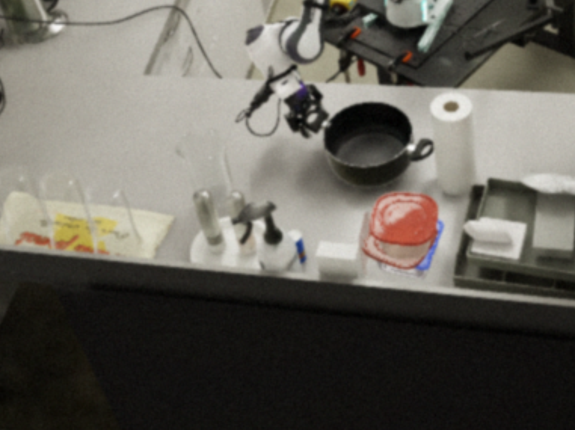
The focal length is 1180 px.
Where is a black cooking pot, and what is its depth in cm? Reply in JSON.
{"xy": [368, 157], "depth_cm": 328.7}
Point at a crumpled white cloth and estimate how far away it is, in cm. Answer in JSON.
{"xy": [565, 190], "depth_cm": 285.5}
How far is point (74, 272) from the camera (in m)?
3.15
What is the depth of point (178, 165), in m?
3.41
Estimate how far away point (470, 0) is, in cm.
373.2
